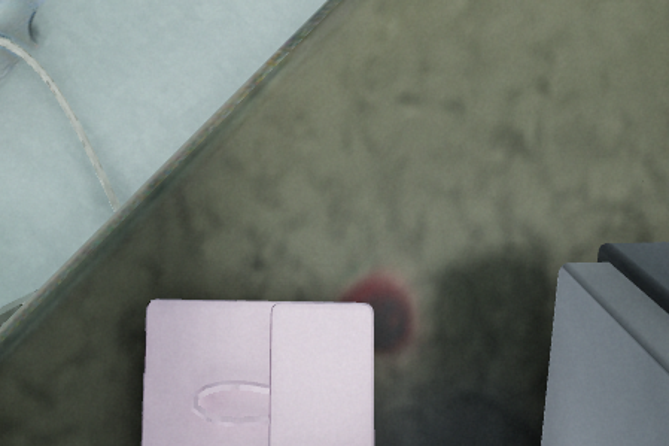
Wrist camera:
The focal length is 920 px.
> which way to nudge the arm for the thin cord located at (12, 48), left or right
left
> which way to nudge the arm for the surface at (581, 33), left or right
right
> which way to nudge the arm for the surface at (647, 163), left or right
right
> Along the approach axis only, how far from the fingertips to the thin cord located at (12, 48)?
12.4 inches or so.
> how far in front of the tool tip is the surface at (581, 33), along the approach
That'd be 1.3 inches.
